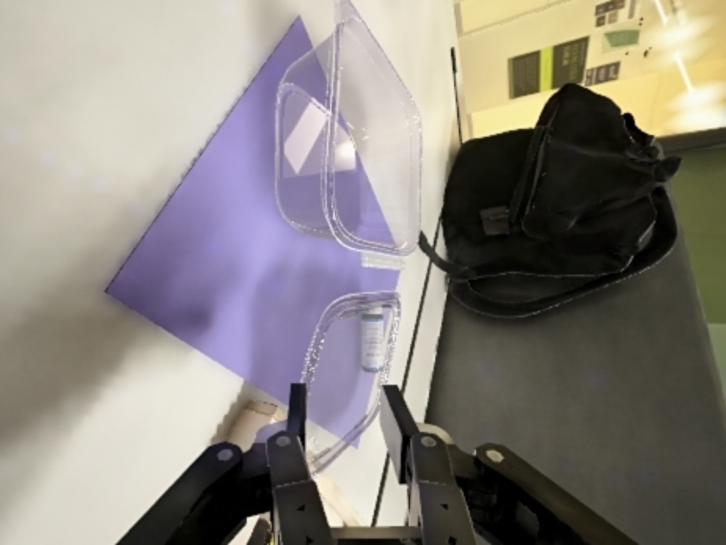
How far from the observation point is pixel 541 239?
2.222 ft

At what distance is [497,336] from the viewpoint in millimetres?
737

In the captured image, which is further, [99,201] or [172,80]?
[172,80]

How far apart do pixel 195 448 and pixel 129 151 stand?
0.16 m

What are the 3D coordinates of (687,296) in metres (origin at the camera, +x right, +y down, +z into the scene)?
(0.539, 0.044, 0.692)

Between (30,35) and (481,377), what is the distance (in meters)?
0.73

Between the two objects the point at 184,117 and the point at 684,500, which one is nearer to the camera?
the point at 184,117

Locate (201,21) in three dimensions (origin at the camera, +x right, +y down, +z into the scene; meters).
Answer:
(-0.094, -0.143, 0.187)

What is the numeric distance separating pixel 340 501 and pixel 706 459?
0.54 m

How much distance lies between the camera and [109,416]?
139 millimetres

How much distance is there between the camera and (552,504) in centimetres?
10.2

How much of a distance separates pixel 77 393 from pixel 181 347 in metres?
0.05

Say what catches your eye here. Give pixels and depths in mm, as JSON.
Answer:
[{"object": "clear container", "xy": [379, 182], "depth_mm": 372}]

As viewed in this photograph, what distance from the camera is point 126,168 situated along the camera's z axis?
0.482 feet

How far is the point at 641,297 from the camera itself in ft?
2.33

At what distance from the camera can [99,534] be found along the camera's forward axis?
0.442 ft

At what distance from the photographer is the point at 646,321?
2.240 feet

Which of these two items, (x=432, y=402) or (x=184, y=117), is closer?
(x=184, y=117)
